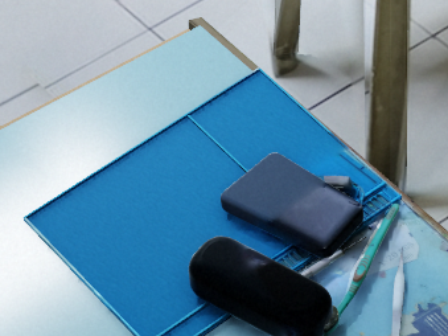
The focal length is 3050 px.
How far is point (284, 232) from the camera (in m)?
2.907
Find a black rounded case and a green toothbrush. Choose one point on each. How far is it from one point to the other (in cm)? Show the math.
Black rounded case: at (261, 291), depth: about 281.4 cm
Green toothbrush: at (386, 220), depth: about 293.1 cm
Difference in the image plane: about 12.6 cm
Depth difference = 293.1 - 281.4 = 11.7 cm
Straight-line distance = sqrt(difference in the image plane^2 + depth difference^2) = sqrt(12.6^2 + 11.7^2) = 17.2 cm
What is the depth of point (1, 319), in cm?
285.4
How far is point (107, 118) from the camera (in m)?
3.060
